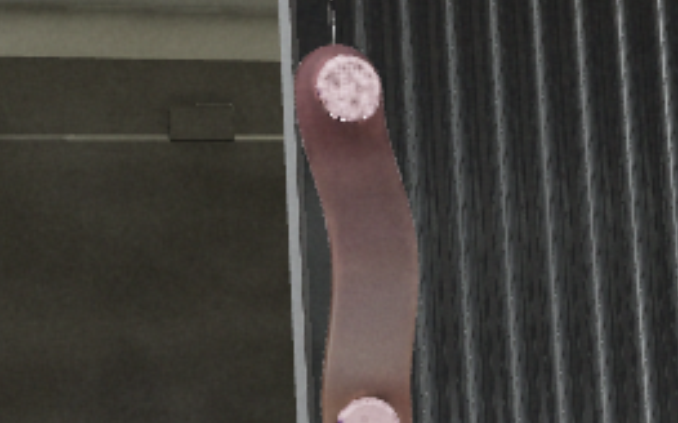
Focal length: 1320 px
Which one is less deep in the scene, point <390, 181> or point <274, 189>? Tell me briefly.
Point <390, 181>.
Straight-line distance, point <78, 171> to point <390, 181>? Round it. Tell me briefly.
Just about 30 centimeters.
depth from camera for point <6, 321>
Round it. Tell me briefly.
Depth: 54 centimeters.
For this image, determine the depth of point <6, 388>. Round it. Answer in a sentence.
I'd say 54 centimeters.
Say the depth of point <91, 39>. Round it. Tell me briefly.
About 57 centimeters.
